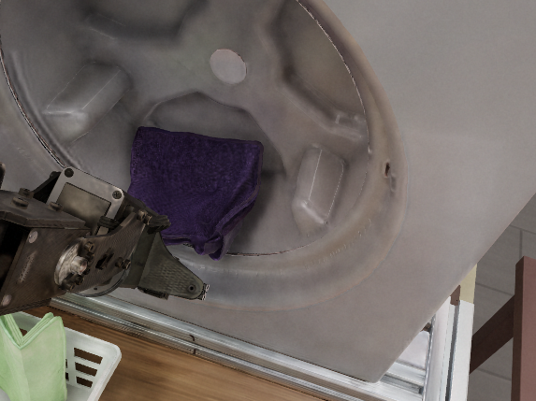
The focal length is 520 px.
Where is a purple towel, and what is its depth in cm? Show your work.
Pixel: (216, 173)
Opposite edges: (129, 186), (254, 202)
Span in the image = √((254 - 129)² + (202 - 186)²) = 126 px
Physical span ≈ 9.7 cm
Depth = focal length × physical span / span in the image = 520 × 9.7 / 126 = 40.0 cm
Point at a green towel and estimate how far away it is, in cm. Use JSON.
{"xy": [27, 369], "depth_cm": 35.1}
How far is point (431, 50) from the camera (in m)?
0.20
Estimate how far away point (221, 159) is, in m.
0.41
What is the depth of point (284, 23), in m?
0.33
